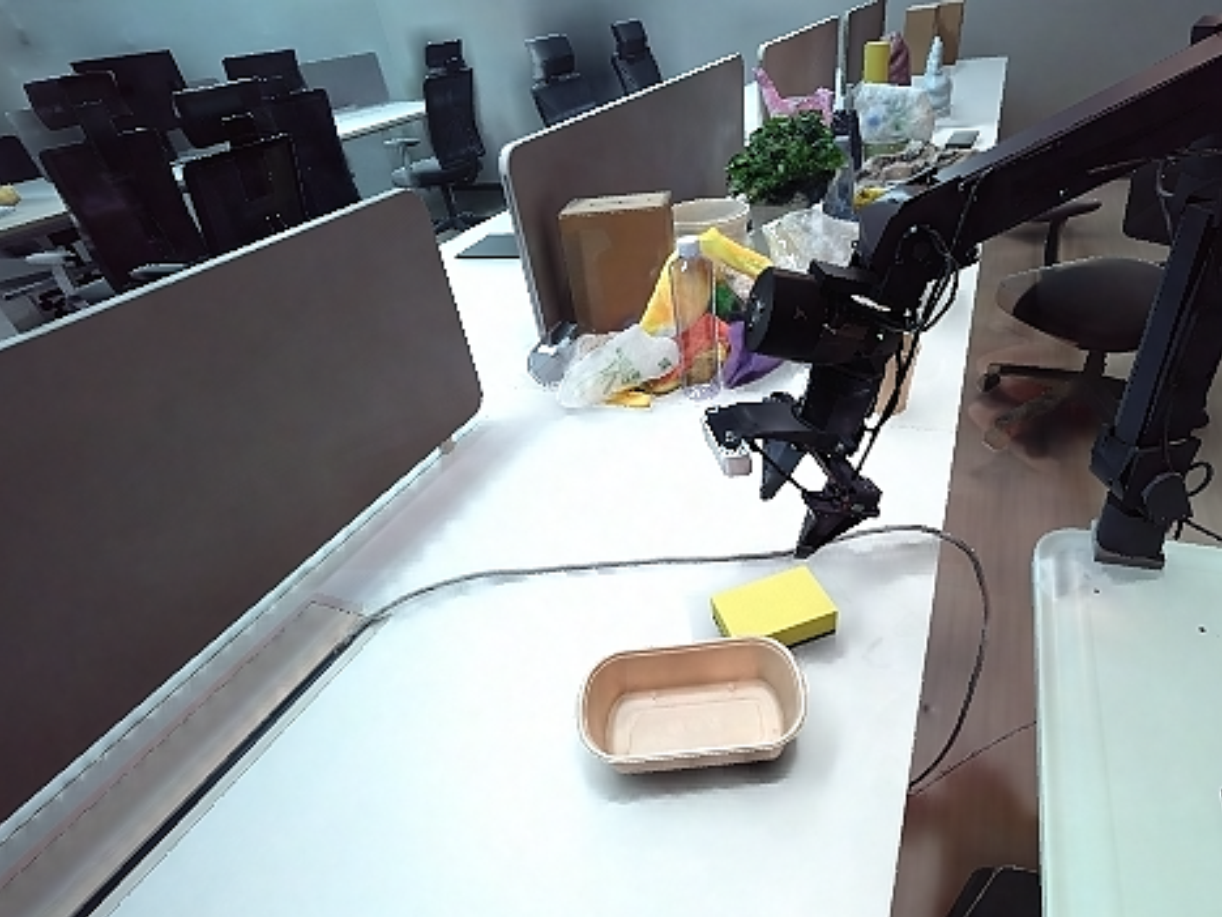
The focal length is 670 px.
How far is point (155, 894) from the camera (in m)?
0.517
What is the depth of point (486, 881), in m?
0.500
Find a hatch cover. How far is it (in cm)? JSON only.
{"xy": [56, 889], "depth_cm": 52.7}
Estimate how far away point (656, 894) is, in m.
0.480
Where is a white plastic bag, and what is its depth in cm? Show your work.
Pixel: (643, 361)
Opposite edges: (561, 382), (664, 337)
Apparent size = √((664 - 561)² + (382 - 337)²) = 112 px
Actual size ≈ 17.5 cm
Distance from the camera = focal length × actual size / apparent size = 670 × 17.5 / 112 = 104.7 cm
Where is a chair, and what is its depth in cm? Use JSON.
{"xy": [1084, 299], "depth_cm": 186.3}
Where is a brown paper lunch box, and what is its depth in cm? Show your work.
Pixel: (755, 691)
Opposite edges: (574, 715), (809, 692)
Apparent size = √((809 - 574)² + (715 - 692)²) = 236 px
Actual size ≈ 19.3 cm
Distance from the camera = focal length × actual size / apparent size = 670 × 19.3 / 236 = 54.8 cm
